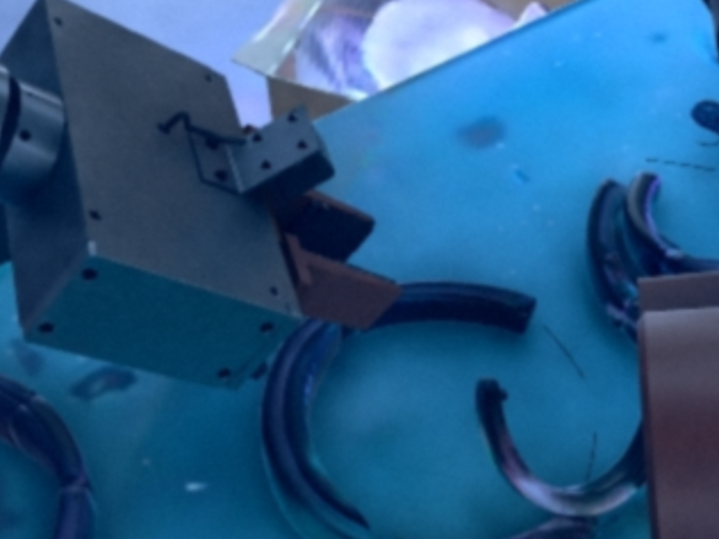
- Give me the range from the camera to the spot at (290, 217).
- 19.9 inches.
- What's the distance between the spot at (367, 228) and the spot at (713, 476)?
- 13.7 inches.
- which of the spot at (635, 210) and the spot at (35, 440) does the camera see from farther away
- The spot at (635, 210).
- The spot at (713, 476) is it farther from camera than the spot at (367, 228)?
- No.
